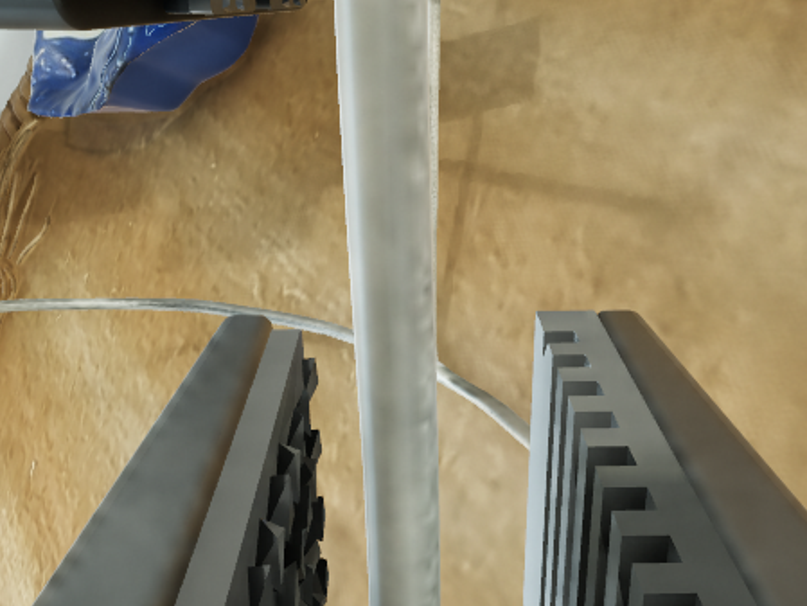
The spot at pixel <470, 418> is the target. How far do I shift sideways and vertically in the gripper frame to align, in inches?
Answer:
The gripper should go 0.7 inches right and 3.4 inches down.
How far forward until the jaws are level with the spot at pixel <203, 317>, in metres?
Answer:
0.304 metres forward.
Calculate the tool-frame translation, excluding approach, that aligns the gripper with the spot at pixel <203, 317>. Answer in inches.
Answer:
Move 3.2 inches left and 3.8 inches down.
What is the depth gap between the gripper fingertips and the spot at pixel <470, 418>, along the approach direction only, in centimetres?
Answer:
About 18.5 centimetres, forward only.
